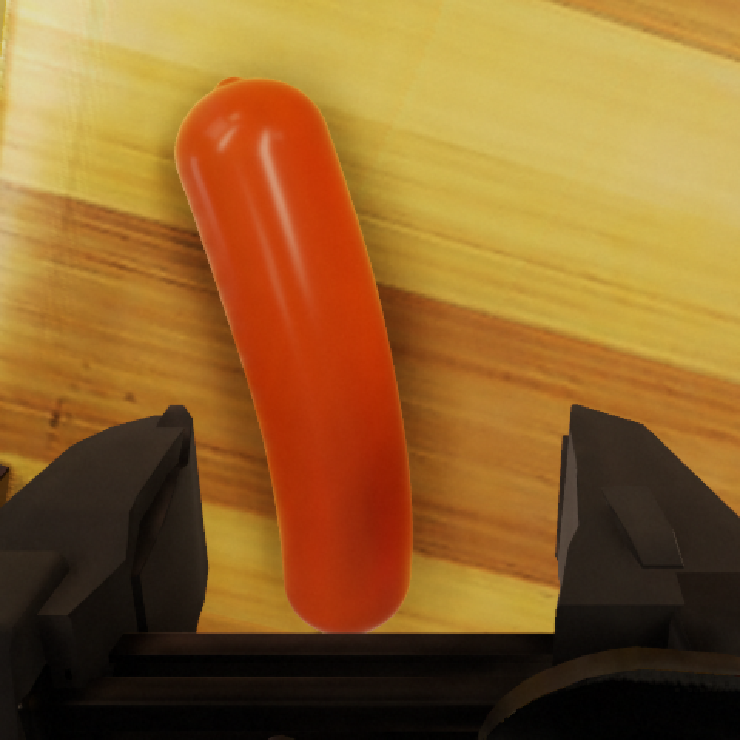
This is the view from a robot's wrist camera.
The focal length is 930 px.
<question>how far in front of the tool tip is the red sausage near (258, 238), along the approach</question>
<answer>~3.6 cm</answer>
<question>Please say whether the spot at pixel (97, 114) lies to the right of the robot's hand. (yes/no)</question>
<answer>no</answer>
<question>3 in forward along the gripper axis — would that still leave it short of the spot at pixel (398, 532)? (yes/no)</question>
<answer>no</answer>
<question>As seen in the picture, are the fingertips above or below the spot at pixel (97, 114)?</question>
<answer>below</answer>
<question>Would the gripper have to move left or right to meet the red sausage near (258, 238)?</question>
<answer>left</answer>
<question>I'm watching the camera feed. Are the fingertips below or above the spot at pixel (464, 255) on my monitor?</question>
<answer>below</answer>
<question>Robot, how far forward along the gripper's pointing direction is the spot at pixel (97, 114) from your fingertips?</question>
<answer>~6.5 cm</answer>
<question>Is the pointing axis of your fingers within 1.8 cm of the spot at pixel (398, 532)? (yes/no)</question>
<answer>no</answer>
